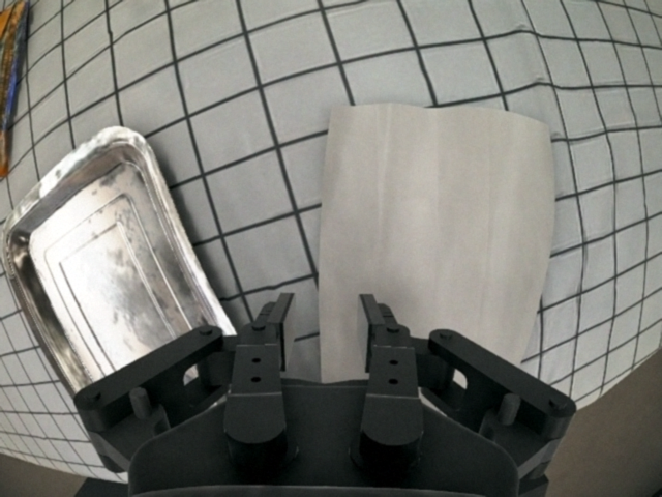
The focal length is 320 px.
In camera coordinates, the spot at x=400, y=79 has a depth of 16.6 cm.
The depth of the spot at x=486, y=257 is 18.6 cm.
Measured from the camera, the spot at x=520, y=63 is 16.1 cm away.
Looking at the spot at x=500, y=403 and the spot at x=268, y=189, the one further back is the spot at x=268, y=189.
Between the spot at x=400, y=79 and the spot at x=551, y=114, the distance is 10.7 cm.
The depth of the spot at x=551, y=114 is 16.7 cm.
